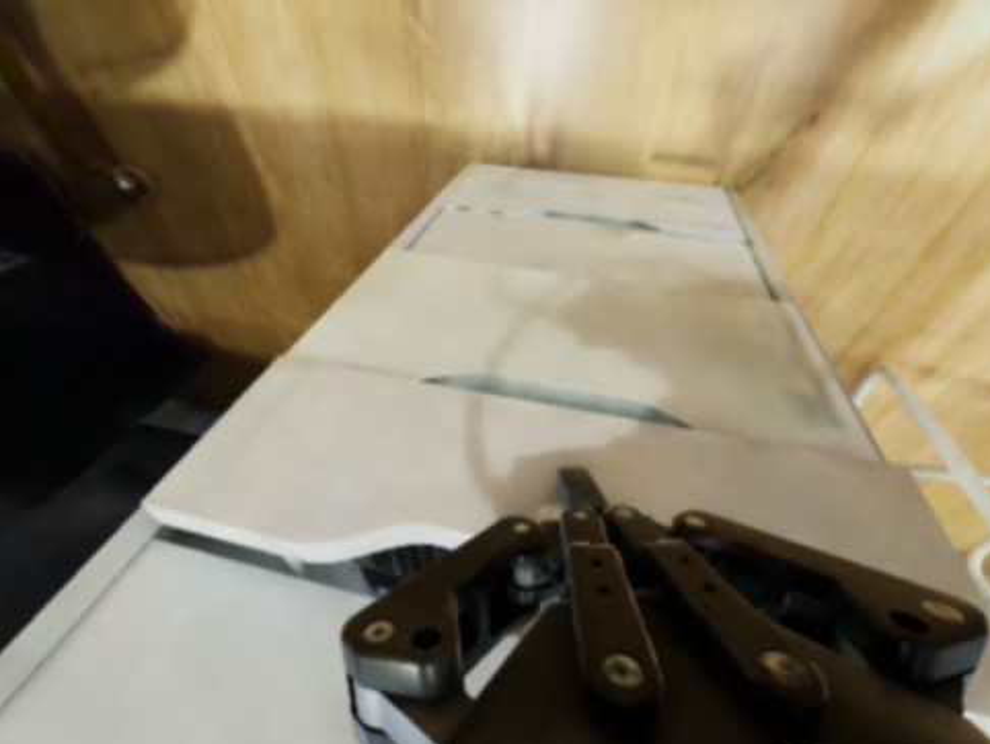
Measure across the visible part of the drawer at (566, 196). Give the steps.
Actual size ~ 32.2 cm
Edges: (461, 185), (735, 215)
Size in pixels = sqrt((735 - 461)**2 + (215 - 185)**2) = 276 px
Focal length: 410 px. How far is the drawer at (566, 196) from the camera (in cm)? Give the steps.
Distance = focal length * actual size / size in pixels = 410 * 32.2 / 276 = 47.8 cm
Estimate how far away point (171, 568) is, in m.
0.171
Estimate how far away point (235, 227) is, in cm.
76.3
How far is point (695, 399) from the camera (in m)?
0.227
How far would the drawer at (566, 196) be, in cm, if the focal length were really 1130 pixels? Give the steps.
Distance = focal length * actual size / size in pixels = 1130 * 32.2 / 276 = 131.8 cm
